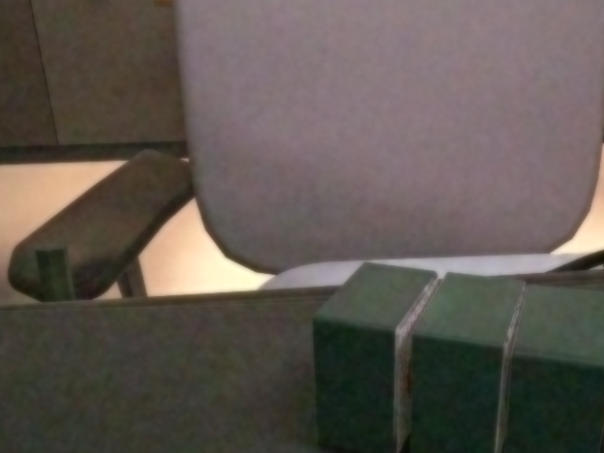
How much more depth does the spot at pixel x=30, y=345 have than the spot at pixel x=380, y=438?
a. 71 millimetres
b. 312 millimetres
c. 149 millimetres
d. 34 millimetres
Answer: a
Which is the closer of the two, the spot at pixel x=218, y=338 or the green sushi slice at x=579, y=339?
a. the green sushi slice at x=579, y=339
b. the spot at pixel x=218, y=338
Answer: a
When you look at this picture and think about how far things are from the camera, which would you say is nearer, the spot at pixel x=603, y=338 or the spot at pixel x=12, y=345?
a. the spot at pixel x=603, y=338
b. the spot at pixel x=12, y=345
Answer: a
Looking at this photo, is the spot at pixel x=305, y=396 or the spot at pixel x=397, y=317 farther from where the picture was taken?
a. the spot at pixel x=305, y=396
b. the spot at pixel x=397, y=317
Answer: a
How far would I have to move to get from the spot at pixel x=397, y=317 to the green sushi slice at x=579, y=339 in a straight line?
a. 14 millimetres
b. 41 millimetres
c. 8 millimetres
d. 24 millimetres
Answer: b
